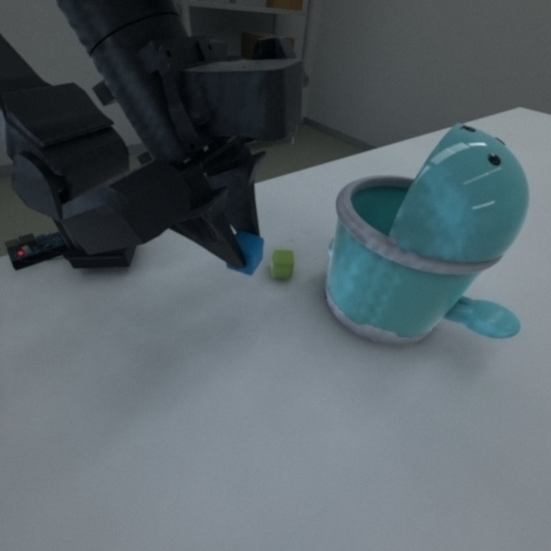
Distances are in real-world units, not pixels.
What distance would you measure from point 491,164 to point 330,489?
0.822 feet

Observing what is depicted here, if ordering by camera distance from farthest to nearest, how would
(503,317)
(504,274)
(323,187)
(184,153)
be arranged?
(323,187), (504,274), (503,317), (184,153)

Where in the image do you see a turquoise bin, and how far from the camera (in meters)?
(379, 271), 0.226 meters

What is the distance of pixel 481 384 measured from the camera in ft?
0.867

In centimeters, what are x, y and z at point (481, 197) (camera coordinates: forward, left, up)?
(17.7, -13.4, 5.1)

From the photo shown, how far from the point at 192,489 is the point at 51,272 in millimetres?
287

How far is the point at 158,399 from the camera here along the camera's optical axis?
0.756 ft

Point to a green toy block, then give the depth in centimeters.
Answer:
(280, 263), 32.5 centimeters

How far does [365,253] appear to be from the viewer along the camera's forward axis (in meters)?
0.227

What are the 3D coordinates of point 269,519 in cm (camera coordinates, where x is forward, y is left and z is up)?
(18.3, 0.4, -16.4)

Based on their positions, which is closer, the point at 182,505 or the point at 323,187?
the point at 182,505

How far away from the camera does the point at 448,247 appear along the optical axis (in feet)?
0.626

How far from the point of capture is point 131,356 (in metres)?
0.255

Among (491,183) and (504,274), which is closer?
(491,183)

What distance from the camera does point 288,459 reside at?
0.682ft

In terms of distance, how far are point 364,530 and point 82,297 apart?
0.330 meters

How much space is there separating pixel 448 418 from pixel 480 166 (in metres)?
0.207

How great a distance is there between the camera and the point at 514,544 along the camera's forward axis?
7.26 inches

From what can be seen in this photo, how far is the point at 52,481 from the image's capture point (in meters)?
0.188
